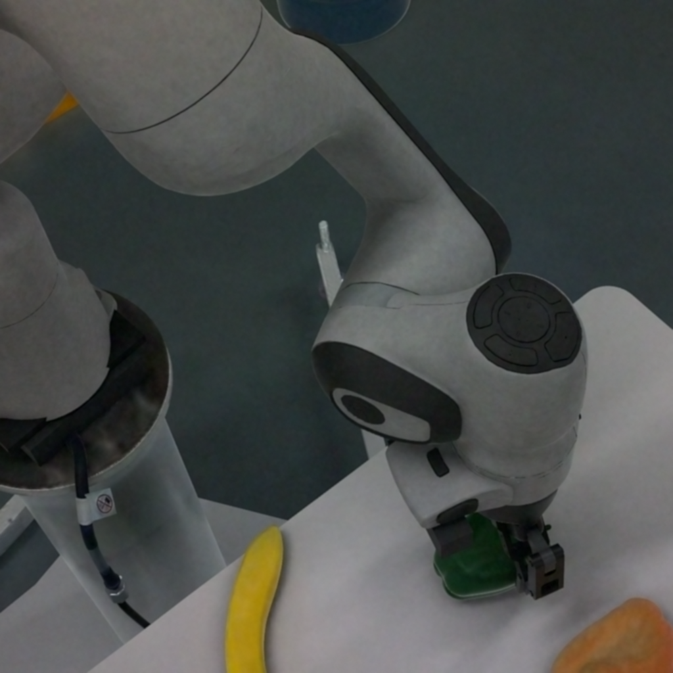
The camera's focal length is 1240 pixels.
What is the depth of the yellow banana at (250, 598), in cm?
108.5
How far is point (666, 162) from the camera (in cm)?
229.6
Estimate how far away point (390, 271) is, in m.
0.809
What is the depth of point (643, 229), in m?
2.219
